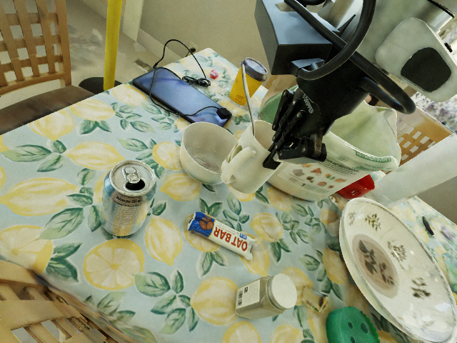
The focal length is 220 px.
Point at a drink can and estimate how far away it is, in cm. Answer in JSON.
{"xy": [123, 211], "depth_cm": 28.5}
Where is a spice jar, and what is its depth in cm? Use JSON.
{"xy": [253, 296], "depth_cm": 32.6}
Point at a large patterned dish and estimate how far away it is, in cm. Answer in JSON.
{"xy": [410, 266], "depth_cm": 60.2}
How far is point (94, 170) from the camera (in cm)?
39.3
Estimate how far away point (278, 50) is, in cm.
14.5
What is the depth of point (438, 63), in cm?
16.4
